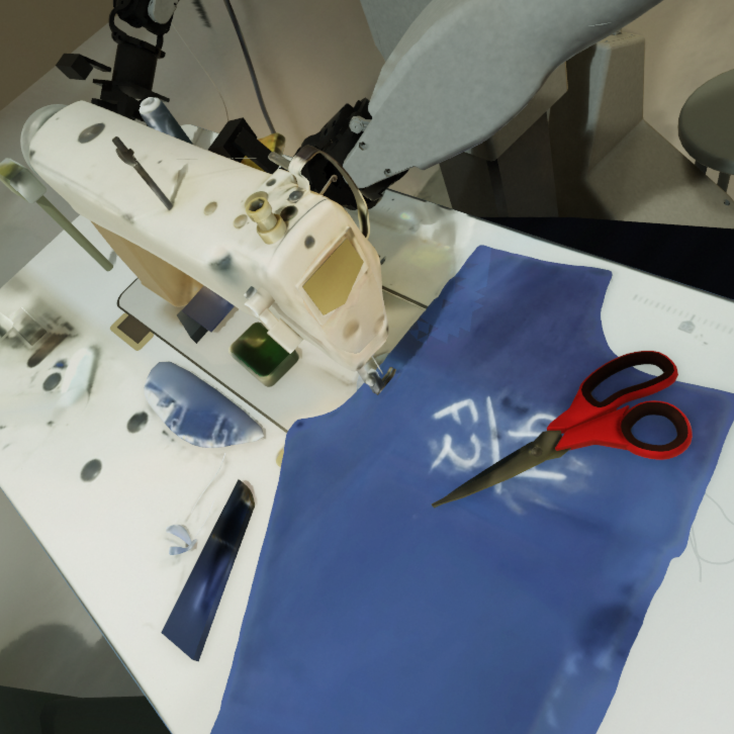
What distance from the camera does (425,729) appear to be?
0.41 metres

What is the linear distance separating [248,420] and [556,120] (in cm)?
73.7

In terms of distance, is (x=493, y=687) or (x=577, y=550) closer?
(x=493, y=687)

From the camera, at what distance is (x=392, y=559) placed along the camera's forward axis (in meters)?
0.48

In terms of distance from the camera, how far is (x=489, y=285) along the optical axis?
590 mm

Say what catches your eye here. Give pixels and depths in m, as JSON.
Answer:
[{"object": "red scissors", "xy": [612, 430], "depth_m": 0.459}, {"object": "cream sewing machine", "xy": [165, 227], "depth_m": 0.466}]

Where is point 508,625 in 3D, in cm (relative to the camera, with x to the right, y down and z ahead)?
(9.9, 18.0, 42.2)

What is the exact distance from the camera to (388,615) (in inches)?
17.87

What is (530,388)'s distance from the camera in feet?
1.69

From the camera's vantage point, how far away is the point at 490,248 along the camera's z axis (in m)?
0.62

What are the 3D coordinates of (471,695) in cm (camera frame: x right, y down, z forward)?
(7.0, 22.1, 40.7)

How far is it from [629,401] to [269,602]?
33.1cm

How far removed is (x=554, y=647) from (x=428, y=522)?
12.7 cm

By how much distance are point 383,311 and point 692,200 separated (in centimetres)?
78.0

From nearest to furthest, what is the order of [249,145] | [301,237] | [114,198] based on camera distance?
[301,237]
[114,198]
[249,145]

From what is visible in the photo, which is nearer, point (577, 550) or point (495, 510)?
point (577, 550)

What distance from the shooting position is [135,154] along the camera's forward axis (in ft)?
1.72

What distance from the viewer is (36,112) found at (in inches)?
26.53
